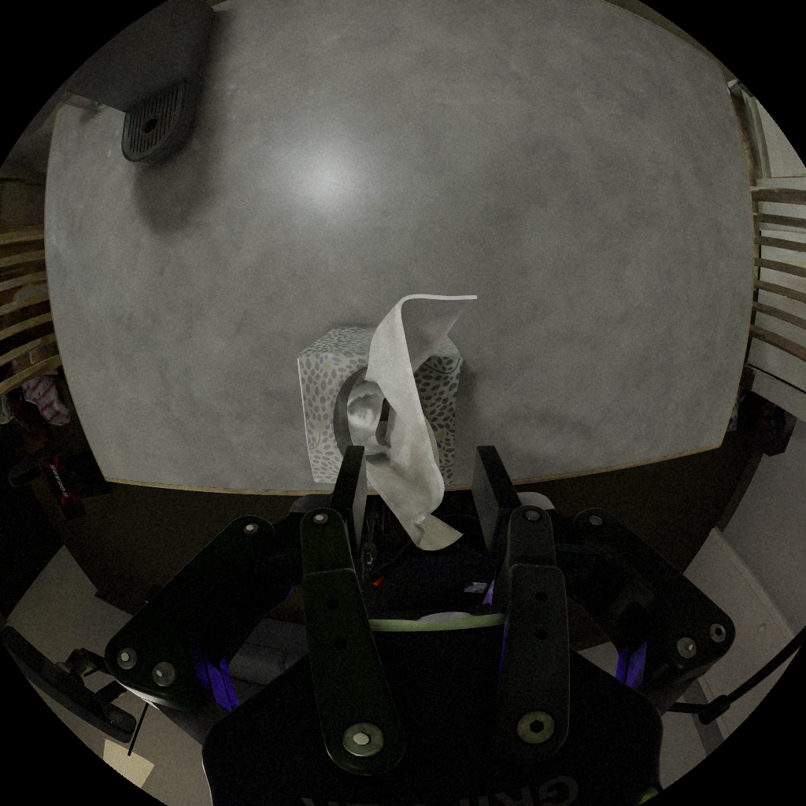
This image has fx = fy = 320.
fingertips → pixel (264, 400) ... 294 millimetres
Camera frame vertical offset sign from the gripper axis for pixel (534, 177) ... up
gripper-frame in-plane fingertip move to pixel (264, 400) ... left by 173 millimetres, then down by 59 millimetres
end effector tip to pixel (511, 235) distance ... 280 millimetres
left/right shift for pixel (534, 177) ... right by 133 millimetres
